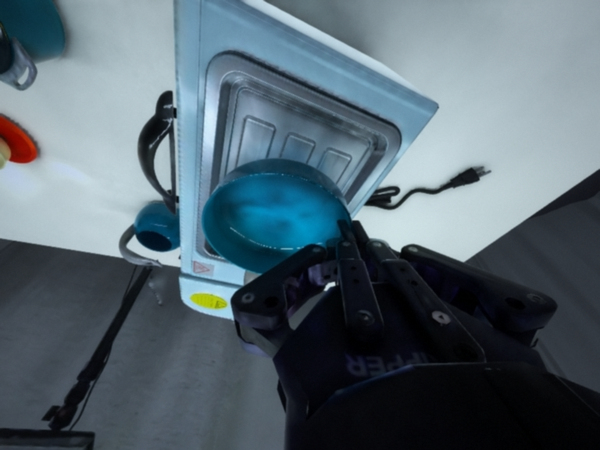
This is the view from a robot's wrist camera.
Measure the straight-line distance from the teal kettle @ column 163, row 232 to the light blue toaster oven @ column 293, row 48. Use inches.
About 17.7 in, straight-line.
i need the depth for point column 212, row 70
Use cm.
It's 13.6 cm away.
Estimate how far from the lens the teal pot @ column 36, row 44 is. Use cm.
Estimated at 25.1 cm.
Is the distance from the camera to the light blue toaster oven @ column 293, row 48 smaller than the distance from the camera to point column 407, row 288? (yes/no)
No.
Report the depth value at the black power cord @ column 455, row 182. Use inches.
16.4 in, roughly.
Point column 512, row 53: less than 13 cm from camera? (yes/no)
No.
